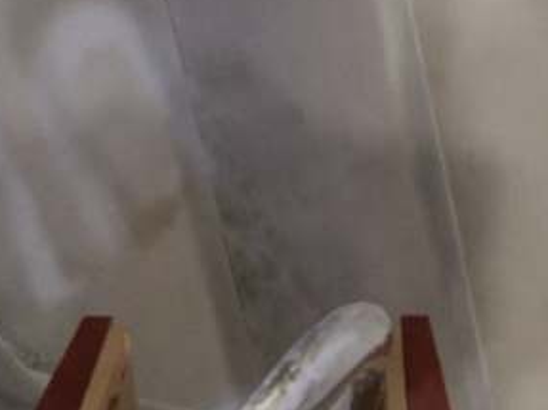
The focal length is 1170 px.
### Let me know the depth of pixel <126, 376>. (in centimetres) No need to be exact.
14 cm

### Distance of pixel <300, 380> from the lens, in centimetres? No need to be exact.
11 cm

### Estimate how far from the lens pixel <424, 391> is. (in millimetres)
125 mm

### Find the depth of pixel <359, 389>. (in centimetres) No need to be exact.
13 cm

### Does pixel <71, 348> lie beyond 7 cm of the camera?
yes

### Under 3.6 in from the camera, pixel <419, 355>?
no

